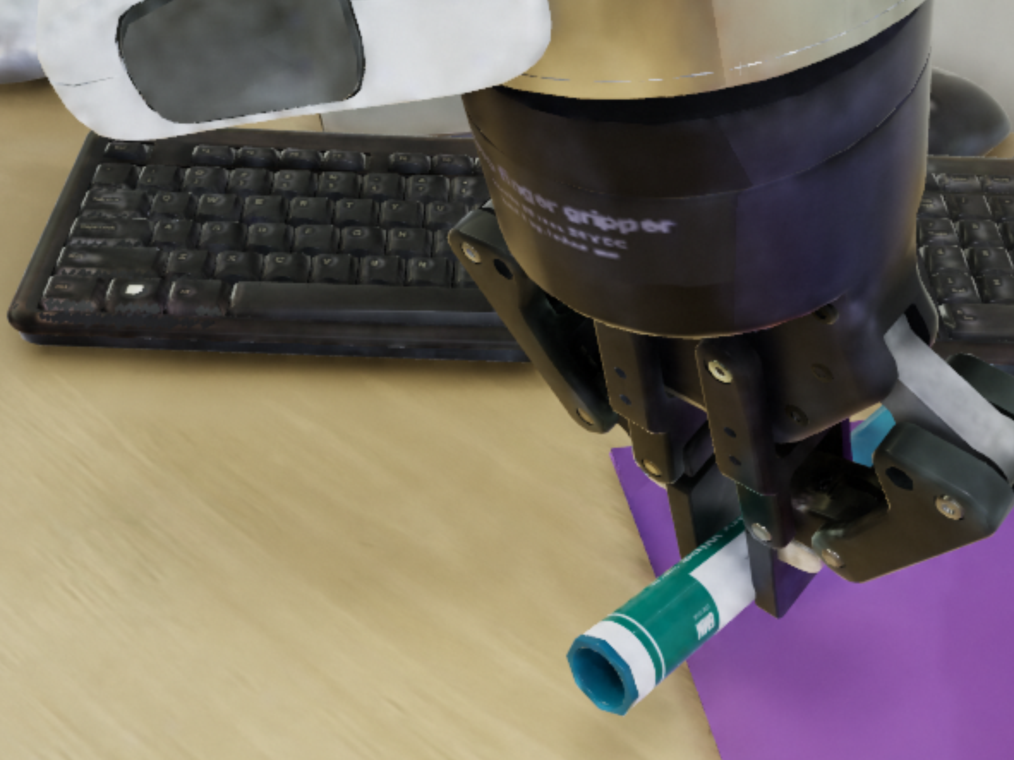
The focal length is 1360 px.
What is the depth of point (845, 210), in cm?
20.2
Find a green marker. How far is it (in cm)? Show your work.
Pixel: (695, 615)
Edges: (646, 586), (700, 646)
Size in the image = sqrt((700 - 646)^2 + (646 - 586)^2) = 81 px
True size ≈ 1.8 cm
Depth = focal length * true size / size in the image = 1360 * 1.8 / 81 = 30.2 cm
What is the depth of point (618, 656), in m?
0.294
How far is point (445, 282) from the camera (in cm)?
53.1
